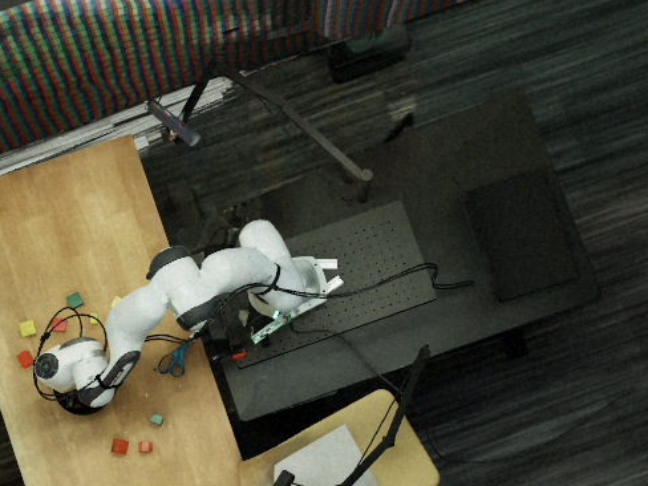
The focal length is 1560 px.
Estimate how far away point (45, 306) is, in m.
4.457
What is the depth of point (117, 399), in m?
4.418
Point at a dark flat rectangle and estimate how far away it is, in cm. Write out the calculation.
Position in the image: (517, 209)
Opposite edges: (500, 180), (537, 291)
Apparent size = sqrt((537 - 500)^2 + (291 - 180)^2) = 117 px
Real size ≈ 34.1 cm
Depth = focal length * real size / apparent size = 1560 * 34.1 / 117 = 454.7 cm
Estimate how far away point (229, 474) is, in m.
4.389
